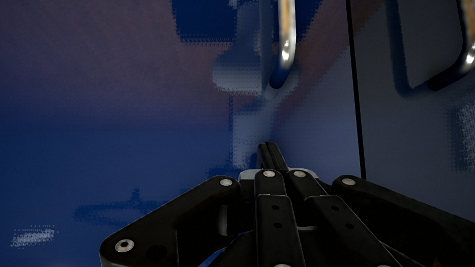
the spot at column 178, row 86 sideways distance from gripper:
left by 0.05 meters
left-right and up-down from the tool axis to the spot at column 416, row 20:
right by 0.11 meters, up by 0.07 meters
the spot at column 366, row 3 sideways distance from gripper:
right by 0.07 meters
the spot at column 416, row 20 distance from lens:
0.20 meters
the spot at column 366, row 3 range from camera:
0.20 meters
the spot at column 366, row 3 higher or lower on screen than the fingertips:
higher
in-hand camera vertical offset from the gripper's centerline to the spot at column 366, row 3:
up by 0.08 meters
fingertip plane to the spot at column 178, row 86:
0.03 meters
